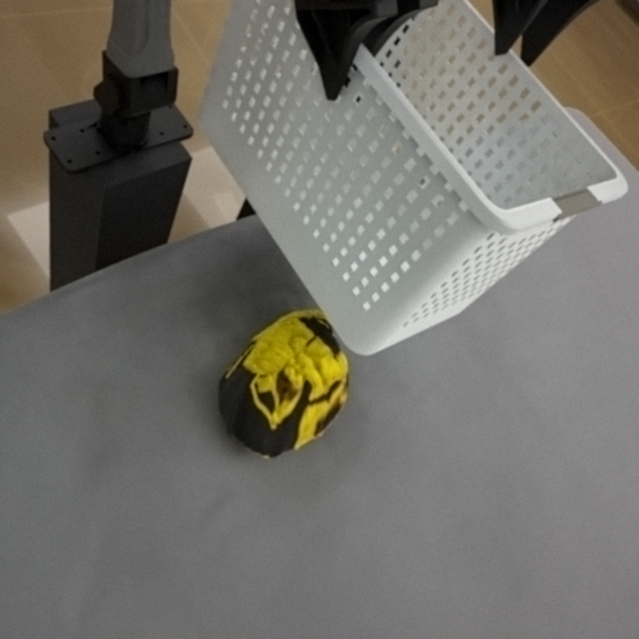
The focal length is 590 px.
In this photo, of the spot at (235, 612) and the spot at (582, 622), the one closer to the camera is the spot at (235, 612).
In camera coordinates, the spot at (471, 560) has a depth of 742 millimeters.
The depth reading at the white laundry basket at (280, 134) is 582 millimeters.
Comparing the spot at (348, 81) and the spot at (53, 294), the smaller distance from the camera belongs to the spot at (348, 81).
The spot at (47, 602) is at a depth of 559 millimeters.
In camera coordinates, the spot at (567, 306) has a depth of 1020 millimeters.
